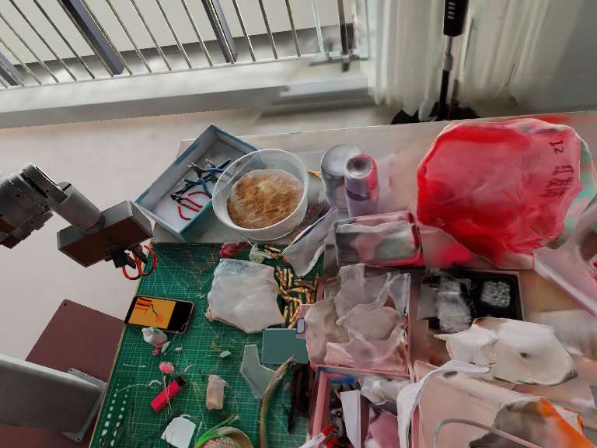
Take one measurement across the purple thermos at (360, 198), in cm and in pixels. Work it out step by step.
True size ≈ 6.5 cm
Opposite edges: (346, 200), (379, 196)
Apparent size = √((379 - 346)² + (200 - 196)²) = 33 px
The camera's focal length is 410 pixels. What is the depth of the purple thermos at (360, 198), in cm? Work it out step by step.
Depth = focal length × true size / apparent size = 410 × 6.5 / 33 = 80.8 cm
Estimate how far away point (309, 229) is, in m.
0.80
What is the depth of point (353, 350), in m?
0.76
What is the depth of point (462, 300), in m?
0.80
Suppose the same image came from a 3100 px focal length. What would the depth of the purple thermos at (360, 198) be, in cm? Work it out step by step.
Depth = focal length × true size / apparent size = 3100 × 6.5 / 33 = 610.6 cm
